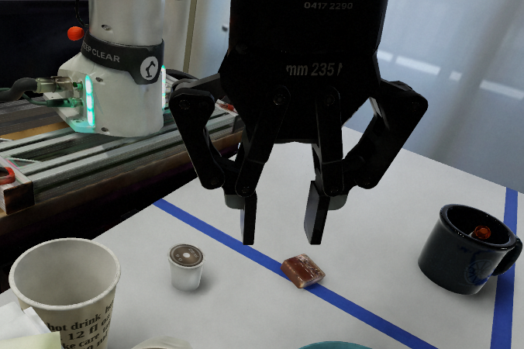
Input: Planning a pinch grasp: is the coffee pod at pixel (187, 264) narrower than the 2 centimeters finger gap?
A: No
B: Yes
Output: A
Input: Planning a pinch grasp: is the small brown packet at pixel (297, 266) narrower than the 10 centimeters finger gap?
A: No
B: Yes
Output: B
Input: Which is the more faraway one, the coffee pod at pixel (187, 264) or the small brown packet at pixel (297, 266)?
A: the coffee pod
B: the small brown packet
Output: B
Input: How long would the coffee pod at pixel (187, 264) be if I held it up to a ruler?
A: 11.4 centimeters
B: 5.9 centimeters
Output: B
Input: How far into the scene is the dark mug at pixel (462, 271), counting from the camera?
A: 83.6 centimeters
B: 167.1 centimeters
C: 59.1 centimeters
D: 118.2 centimeters
Output: C
